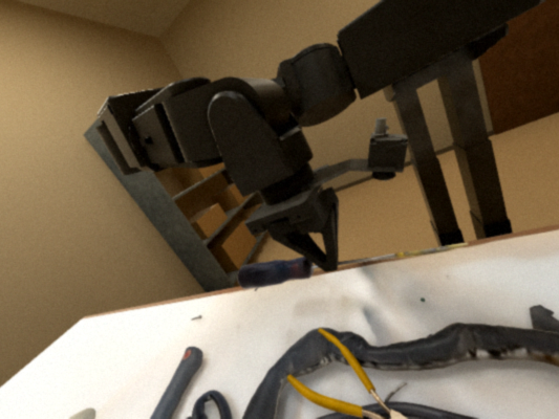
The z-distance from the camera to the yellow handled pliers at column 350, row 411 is 17 centimetres.
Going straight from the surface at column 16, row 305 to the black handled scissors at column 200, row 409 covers 159 centimetres.
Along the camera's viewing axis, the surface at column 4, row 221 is 118 centimetres out.
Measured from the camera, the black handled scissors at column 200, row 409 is 24 centimetres away.
